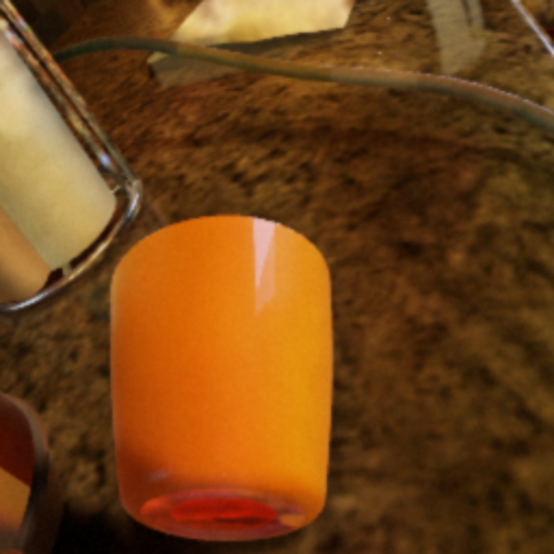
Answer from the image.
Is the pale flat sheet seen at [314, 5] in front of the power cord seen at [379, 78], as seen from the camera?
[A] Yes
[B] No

B

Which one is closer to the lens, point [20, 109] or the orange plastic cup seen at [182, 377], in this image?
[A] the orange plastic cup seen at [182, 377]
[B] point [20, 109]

A

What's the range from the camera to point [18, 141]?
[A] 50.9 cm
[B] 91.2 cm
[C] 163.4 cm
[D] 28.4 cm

D

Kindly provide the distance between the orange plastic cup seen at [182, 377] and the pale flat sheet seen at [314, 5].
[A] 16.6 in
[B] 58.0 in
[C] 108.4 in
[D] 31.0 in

A

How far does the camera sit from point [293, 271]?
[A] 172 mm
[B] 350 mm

A

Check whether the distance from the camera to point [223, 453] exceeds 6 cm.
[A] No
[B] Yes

B

